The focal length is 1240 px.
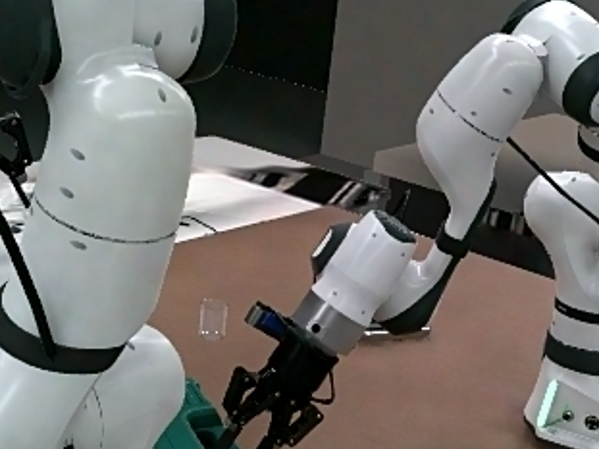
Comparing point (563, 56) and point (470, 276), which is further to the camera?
point (470, 276)

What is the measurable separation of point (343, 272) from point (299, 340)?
102 mm

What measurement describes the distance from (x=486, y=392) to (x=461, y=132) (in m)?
0.658

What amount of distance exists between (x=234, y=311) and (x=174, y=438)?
70.8 centimetres

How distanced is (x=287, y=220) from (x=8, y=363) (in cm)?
194.3

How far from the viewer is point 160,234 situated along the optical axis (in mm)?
914

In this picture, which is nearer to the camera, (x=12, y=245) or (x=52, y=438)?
(x=12, y=245)

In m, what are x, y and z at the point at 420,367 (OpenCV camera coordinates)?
(0.208, 0.244, 2.119)

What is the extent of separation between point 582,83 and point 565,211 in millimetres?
333

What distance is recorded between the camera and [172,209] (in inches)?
35.88

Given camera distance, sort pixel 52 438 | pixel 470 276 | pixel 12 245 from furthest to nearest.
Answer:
pixel 470 276
pixel 52 438
pixel 12 245

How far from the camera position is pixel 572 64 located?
1508mm

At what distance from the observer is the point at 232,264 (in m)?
2.521

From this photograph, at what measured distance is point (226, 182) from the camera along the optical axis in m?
3.136

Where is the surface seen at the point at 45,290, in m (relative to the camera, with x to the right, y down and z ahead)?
(-0.185, 0.048, 0.916)

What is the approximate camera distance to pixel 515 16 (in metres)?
1.590

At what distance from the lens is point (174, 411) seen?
1.073 m

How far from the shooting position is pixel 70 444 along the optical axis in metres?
0.960

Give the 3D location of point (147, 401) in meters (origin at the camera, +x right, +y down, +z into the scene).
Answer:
(-0.125, 0.146, 1.028)

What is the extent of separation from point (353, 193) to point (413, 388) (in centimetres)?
118.7

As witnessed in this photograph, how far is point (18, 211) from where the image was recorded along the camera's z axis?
2727mm

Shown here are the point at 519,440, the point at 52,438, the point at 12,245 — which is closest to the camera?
the point at 12,245

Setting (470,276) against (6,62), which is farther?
(470,276)
